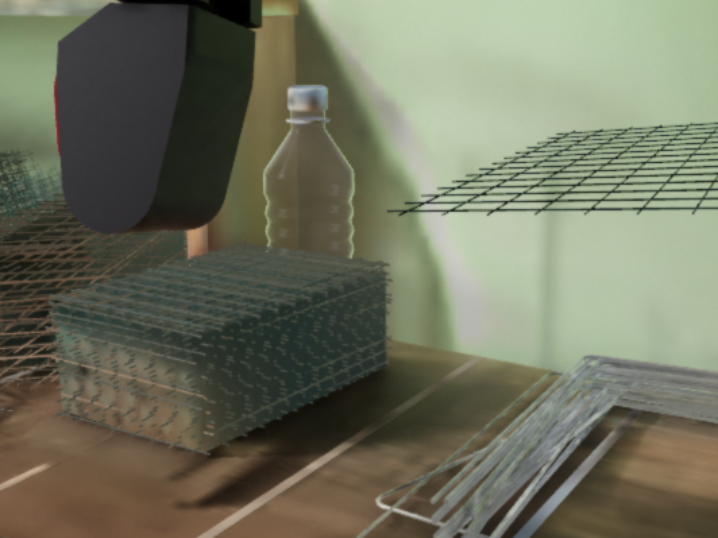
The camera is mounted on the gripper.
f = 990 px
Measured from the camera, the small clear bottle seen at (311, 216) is 51.1 cm away.
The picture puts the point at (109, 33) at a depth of 23.4 cm.
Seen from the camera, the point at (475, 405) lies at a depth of 46.0 cm.
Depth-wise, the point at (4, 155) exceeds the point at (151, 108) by 41.7 cm.
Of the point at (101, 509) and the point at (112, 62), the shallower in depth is the point at (112, 62).
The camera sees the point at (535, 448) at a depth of 37.4 cm.
